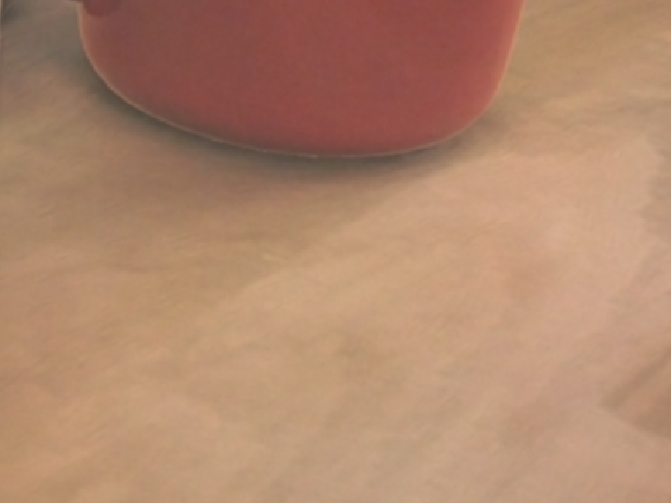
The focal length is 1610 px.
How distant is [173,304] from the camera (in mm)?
230

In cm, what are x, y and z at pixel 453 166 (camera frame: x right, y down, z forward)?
(2.1, -1.5, 28.5)

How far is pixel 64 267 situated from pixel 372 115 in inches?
2.53

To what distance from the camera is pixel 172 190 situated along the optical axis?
26.1 cm

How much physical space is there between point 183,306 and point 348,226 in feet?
0.130

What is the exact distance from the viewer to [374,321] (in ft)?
0.770

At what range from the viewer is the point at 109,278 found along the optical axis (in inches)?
9.19

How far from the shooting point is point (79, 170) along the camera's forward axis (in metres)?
0.262

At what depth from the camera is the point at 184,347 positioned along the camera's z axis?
0.723 feet

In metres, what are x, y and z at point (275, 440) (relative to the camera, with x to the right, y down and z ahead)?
(-0.008, 0.024, 0.205)

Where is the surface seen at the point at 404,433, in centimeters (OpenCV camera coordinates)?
(0.9, 2.4, 21.1)

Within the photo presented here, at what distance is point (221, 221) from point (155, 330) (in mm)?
36

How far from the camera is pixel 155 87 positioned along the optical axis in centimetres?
27.4

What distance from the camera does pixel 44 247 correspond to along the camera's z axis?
23.8 cm

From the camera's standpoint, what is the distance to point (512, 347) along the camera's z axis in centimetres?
23.4

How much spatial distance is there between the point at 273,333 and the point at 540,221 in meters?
0.063

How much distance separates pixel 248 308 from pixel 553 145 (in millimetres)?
89
